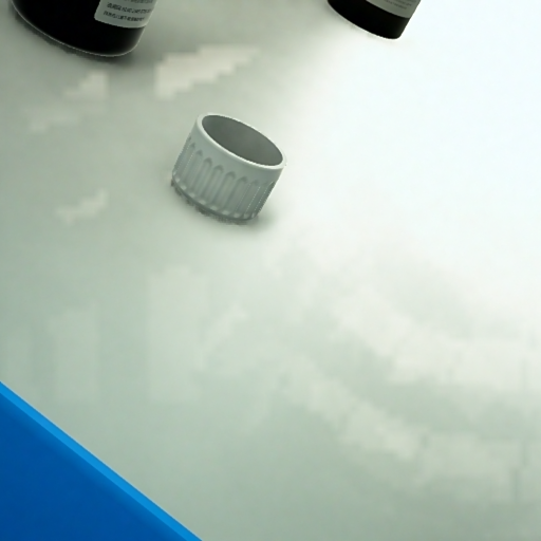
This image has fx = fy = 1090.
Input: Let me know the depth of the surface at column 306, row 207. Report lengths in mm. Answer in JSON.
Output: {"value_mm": 358}
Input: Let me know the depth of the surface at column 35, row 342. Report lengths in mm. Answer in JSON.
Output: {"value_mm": 231}
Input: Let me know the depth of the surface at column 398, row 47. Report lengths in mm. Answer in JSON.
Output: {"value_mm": 601}
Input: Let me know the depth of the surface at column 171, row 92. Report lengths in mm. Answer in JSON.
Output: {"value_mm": 386}
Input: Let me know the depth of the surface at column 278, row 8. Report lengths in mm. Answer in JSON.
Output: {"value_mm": 548}
